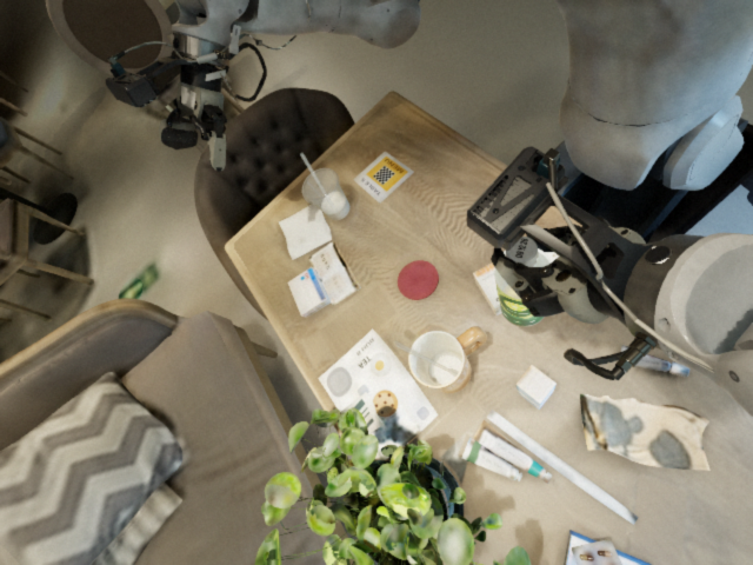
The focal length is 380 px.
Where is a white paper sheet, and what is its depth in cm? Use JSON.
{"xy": [313, 224], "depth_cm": 95.3}
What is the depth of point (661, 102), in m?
0.505
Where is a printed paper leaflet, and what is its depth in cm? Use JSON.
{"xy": [407, 400], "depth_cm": 71.3}
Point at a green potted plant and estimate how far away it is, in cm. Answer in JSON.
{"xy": [422, 510], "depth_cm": 39.7}
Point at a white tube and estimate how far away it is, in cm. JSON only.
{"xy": [481, 454], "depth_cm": 63.4}
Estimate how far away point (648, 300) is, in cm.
22.2
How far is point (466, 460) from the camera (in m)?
0.644
